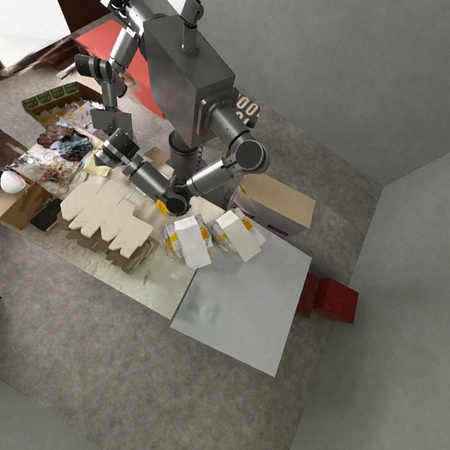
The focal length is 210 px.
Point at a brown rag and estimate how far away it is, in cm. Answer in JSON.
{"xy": [51, 132], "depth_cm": 110.6}
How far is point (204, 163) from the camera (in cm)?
179.6
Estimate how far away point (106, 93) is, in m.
0.815
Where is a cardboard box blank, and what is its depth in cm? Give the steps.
Location: (95, 209)
Opposite edges: (74, 189), (151, 231)
Apparent size = √((151 - 74)² + (231 - 189)²) = 88 px
Real size ≈ 37.5 cm
Depth = focal length × real size / apparent size = 210 × 37.5 / 88 = 89.5 cm
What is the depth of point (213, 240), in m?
1.132
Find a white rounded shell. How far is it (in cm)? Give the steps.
Location: (8, 181)
Opposite edges: (7, 192), (16, 173)
Apparent size = √((16 - 7)² + (192 - 173)²) = 21 px
Real size ≈ 8.6 cm
Depth = focal length × real size / apparent size = 210 × 8.6 / 21 = 86.0 cm
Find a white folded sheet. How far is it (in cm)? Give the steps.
Location: (186, 239)
Opposite edges: (183, 218), (200, 267)
Apparent size = √((200 - 183)² + (267 - 218)²) = 52 px
Real size ≈ 25.0 cm
Depth = focal length × real size / apparent size = 210 × 25.0 / 52 = 101.0 cm
